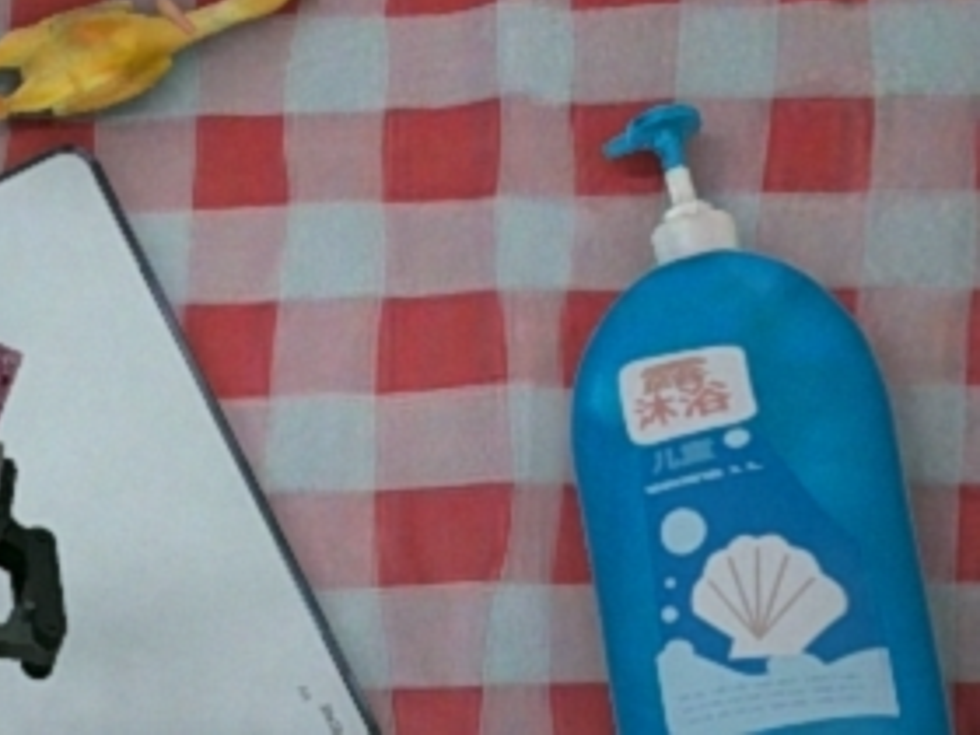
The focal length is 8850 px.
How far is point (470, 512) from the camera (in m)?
3.604
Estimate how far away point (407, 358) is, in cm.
363.4
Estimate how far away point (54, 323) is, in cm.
367.2
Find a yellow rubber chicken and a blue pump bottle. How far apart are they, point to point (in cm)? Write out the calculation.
Yellow rubber chicken: pixel (113, 50), depth: about 367.9 cm
Blue pump bottle: pixel (764, 446), depth: about 351.8 cm
Difference in the image plane: about 29.5 cm
Depth difference = 367.9 - 351.8 = 16.1 cm
Total distance = sqrt(difference in the image plane^2 + depth difference^2) = sqrt(29.5^2 + 16.1^2) = 33.6 cm
